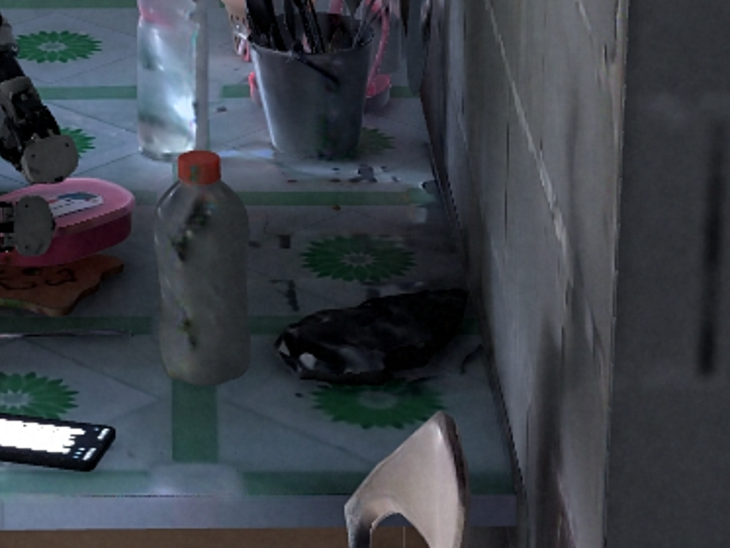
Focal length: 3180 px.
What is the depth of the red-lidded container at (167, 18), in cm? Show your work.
Real span ≈ 7.6 cm
Edges: (137, 55), (207, 55)
Span in the image = 207 - 137 = 70 px
Depth = focal length · real span / span in the image = 3180 · 7.6 / 70 = 345.3 cm
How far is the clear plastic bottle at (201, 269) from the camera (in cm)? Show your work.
Real span ≈ 19.1 cm
Edges: (201, 186), (201, 385)
Span in the image = 385 - 186 = 199 px
Depth = focal length · real span / span in the image = 3180 · 19.1 / 199 = 305.2 cm
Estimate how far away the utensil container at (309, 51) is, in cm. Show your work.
Real span ≈ 13.3 cm
Edges: (248, 44), (369, 58)
Span in the image = √((369 - 248)² + (58 - 44)²) = 122 px
Depth = focal length · real span / span in the image = 3180 · 13.3 / 122 = 346.7 cm
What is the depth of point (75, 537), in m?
2.849
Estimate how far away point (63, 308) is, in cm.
312.0
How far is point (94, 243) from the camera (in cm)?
317.3
